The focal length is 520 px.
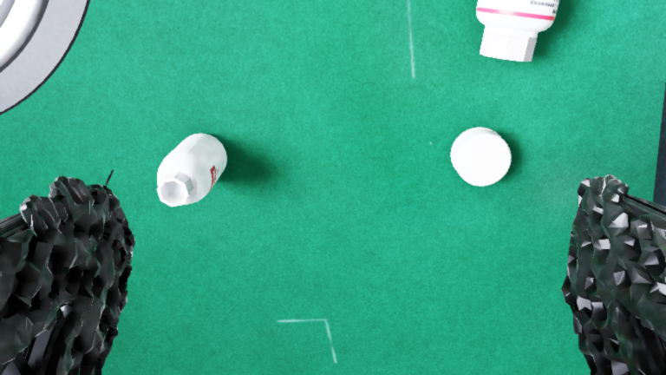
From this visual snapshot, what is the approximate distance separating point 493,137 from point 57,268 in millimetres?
241

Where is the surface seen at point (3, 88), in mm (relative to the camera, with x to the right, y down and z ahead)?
(-178, -53, 282)

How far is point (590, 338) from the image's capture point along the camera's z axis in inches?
2.93

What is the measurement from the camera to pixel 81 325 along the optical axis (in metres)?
0.069

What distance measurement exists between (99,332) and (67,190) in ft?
0.069

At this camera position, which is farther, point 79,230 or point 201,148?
point 201,148

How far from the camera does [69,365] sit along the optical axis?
6.6cm

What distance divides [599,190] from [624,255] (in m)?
0.010

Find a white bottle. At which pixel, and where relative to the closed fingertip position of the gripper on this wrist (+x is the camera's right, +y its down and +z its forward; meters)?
(179, 184), offset (-0.074, -0.006, 0.165)

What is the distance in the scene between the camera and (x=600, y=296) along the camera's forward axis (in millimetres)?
71

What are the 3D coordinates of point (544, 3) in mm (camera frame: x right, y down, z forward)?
(93, -81, 230)

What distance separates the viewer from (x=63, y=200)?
6.5 centimetres

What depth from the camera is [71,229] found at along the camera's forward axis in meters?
0.066

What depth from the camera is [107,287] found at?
7.7 centimetres

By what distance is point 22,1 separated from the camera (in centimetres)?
26.3

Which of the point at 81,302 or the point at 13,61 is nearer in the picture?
the point at 81,302

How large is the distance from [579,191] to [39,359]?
77 mm

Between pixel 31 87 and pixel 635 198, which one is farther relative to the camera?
pixel 31 87
